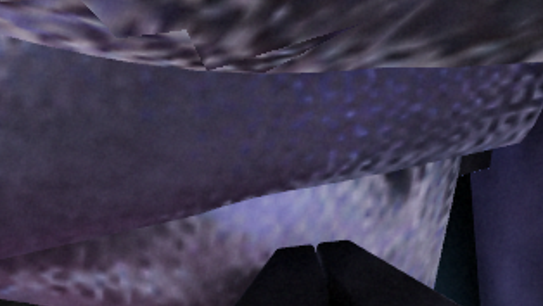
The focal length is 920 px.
<question>what depth is the surface at (426, 75) at
Tell me briefly.</question>
<answer>0.098 meters, roughly.</answer>
<question>Give me the depth of the surface at (111, 223). Tell me briefly.</question>
<answer>Estimated at 0.097 meters.</answer>
<question>Could you estimate how far the surface at (68, 239) is from the camera? Tell me briefly.</question>
<answer>I'd say 0.098 meters.</answer>
<question>Measure how far the surface at (300, 114) and the surface at (220, 170) are from each other. Tell me briefly.</question>
<answer>It comes to 0.010 meters.</answer>
<question>Tell me how far into the scene the surface at (182, 213) sits, measured from the camera. Tell me briefly.</question>
<answer>0.101 meters.</answer>
<question>Find the depth of the surface at (220, 170). Tell me briefly.</question>
<answer>Maybe 0.096 meters.</answer>
<question>Distance, the surface at (426, 75) to the surface at (111, 223)? Tell me briefly.</question>
<answer>About 0.037 meters apart.</answer>
